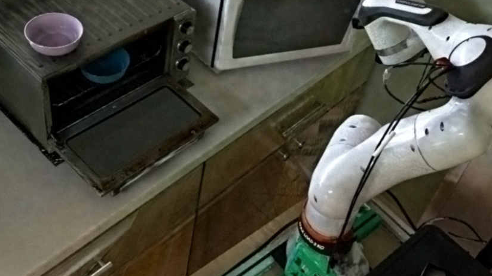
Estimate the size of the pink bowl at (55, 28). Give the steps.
Physical size ≈ 11.4 cm
Opposite edges: (24, 34), (82, 34)
Size in the image = 82 - 24 = 58 px
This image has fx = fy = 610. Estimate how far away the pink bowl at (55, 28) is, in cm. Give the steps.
Distance = focal length * physical size / size in the image = 610 * 11.4 / 58 = 119.9 cm
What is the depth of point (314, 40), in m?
1.725
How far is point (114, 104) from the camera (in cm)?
145.2
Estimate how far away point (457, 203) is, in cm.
213.2
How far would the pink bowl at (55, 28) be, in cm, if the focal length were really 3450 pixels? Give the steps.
Distance = focal length * physical size / size in the image = 3450 * 11.4 / 58 = 678.1 cm
